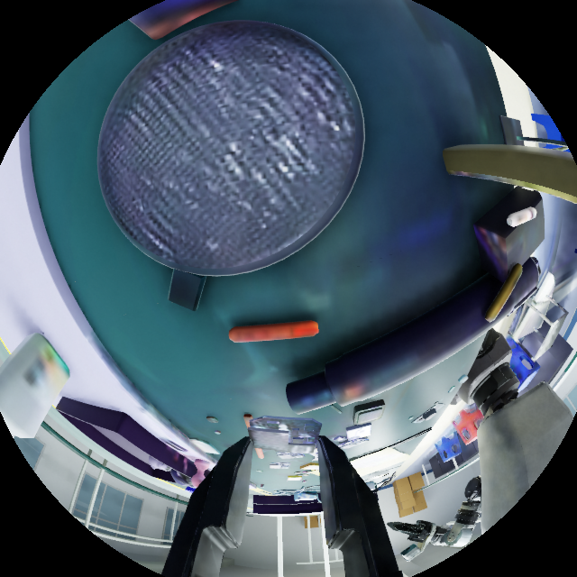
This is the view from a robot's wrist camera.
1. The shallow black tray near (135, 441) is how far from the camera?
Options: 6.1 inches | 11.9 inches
6.1 inches
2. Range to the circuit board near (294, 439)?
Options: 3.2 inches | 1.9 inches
3.2 inches
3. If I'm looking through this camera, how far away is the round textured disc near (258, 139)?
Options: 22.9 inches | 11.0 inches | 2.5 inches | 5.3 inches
2.5 inches
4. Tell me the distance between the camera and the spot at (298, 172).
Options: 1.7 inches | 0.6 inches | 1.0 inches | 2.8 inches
2.8 inches
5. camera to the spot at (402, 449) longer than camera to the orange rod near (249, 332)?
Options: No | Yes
Yes
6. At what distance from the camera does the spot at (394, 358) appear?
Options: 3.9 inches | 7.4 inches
3.9 inches
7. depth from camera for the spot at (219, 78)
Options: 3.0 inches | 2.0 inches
2.0 inches
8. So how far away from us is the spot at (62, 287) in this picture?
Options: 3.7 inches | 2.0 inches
3.7 inches
